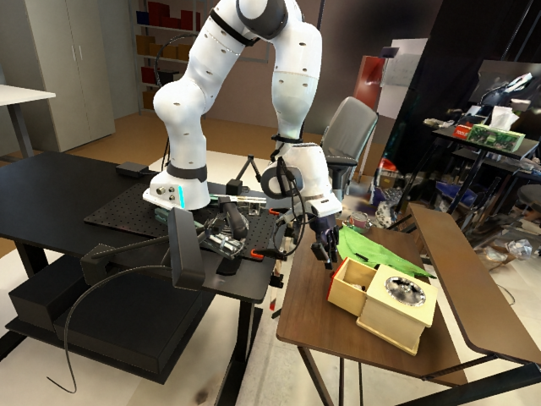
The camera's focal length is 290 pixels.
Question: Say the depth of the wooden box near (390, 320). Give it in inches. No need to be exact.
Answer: about 28 inches

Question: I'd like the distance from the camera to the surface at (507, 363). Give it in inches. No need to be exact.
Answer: about 59 inches

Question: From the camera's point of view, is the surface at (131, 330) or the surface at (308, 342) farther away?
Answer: the surface at (131, 330)

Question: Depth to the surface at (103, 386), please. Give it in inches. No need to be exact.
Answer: about 48 inches

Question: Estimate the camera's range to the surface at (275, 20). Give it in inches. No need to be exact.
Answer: about 24 inches

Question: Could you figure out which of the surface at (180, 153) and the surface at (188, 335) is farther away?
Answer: the surface at (188, 335)

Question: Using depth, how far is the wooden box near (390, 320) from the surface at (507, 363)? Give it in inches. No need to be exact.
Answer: about 53 inches

